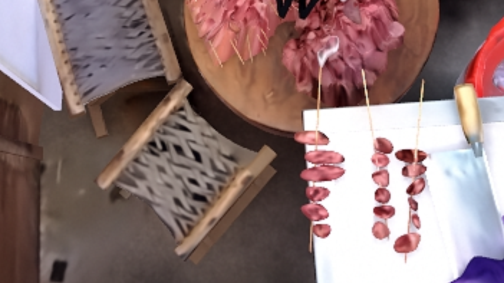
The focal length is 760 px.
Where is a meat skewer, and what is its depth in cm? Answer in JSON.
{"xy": [315, 174], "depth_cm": 119.2}
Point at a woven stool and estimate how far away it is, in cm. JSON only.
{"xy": [91, 43], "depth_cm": 160.3}
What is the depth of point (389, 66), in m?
1.399
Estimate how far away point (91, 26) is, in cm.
161.5
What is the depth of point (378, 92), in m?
1.387
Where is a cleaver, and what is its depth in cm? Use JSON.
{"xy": [473, 184], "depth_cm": 117.1}
